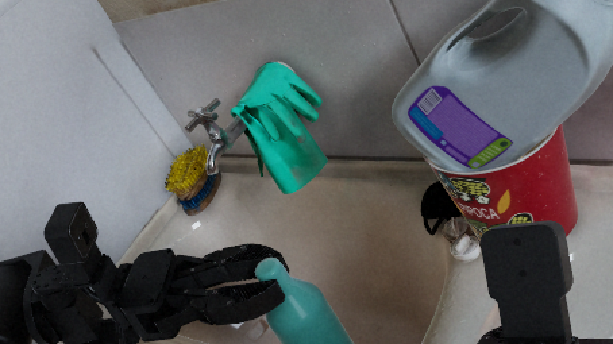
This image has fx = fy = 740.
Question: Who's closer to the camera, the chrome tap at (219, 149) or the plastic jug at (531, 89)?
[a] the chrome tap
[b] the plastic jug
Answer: [b]

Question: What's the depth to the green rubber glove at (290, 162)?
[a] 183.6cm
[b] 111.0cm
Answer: [b]

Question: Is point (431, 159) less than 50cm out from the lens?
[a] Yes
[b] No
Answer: [b]

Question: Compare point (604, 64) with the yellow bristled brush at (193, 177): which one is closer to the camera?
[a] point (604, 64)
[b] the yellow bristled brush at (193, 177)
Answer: [a]

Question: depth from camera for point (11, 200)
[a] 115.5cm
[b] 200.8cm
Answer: [a]

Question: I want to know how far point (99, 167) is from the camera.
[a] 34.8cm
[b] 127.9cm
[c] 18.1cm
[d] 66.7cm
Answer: [b]

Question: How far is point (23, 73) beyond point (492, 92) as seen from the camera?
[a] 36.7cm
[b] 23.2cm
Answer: [a]

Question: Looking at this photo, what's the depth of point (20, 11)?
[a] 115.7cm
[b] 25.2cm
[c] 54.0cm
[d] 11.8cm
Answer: [a]

